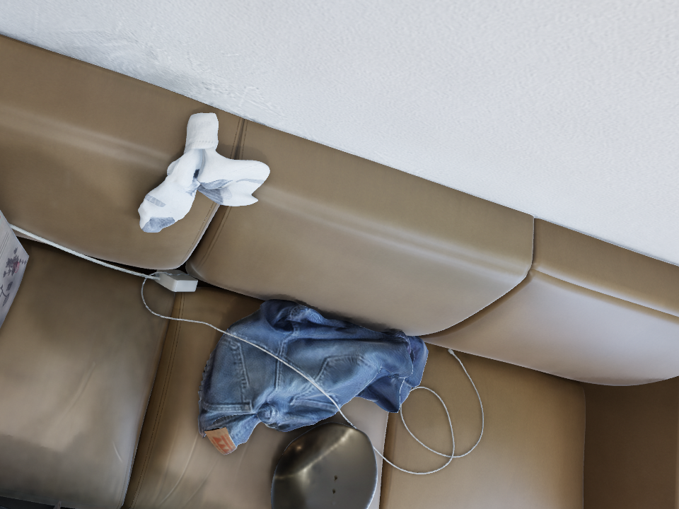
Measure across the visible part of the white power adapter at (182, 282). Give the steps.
True size: about 9.3 cm
Endpoints: (156, 281), (197, 284)
Size in pixels = sqrt((197 - 156)^2 + (284 - 281)^2) = 41 px
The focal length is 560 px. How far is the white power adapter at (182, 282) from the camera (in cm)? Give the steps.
Distance from the camera = focal length * true size / size in pixels = 560 * 9.3 / 41 = 127.0 cm
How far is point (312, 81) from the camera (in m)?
0.78
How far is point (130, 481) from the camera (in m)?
1.18
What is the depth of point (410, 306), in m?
1.14
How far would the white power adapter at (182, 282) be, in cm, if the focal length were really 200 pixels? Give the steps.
Distance from the camera = focal length * true size / size in pixels = 200 * 9.3 / 41 = 45.4 cm
